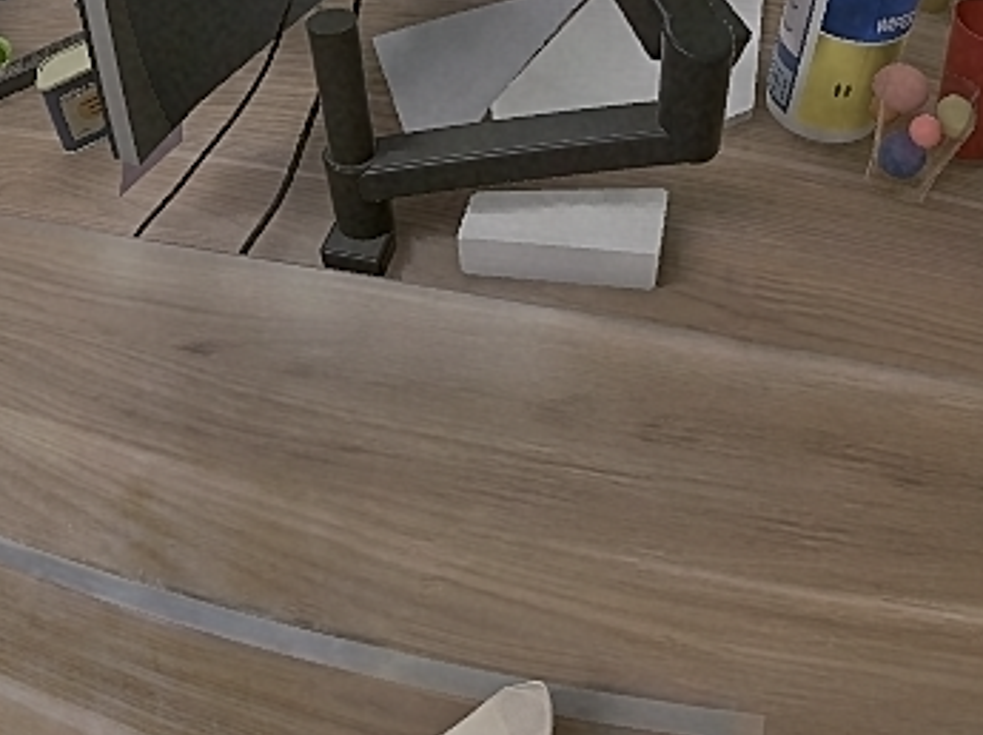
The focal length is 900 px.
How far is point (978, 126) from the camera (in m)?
0.75
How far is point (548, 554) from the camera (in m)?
0.49
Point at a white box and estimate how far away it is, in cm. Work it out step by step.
Location: (545, 249)
Edges: (458, 239), (661, 239)
Size in the image = 661 − 458 = 203 px
Actual size ≈ 14.4 cm
Depth = focal length × actual size / size in the image = 900 × 14.4 / 203 = 63.8 cm
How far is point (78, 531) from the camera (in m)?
0.47
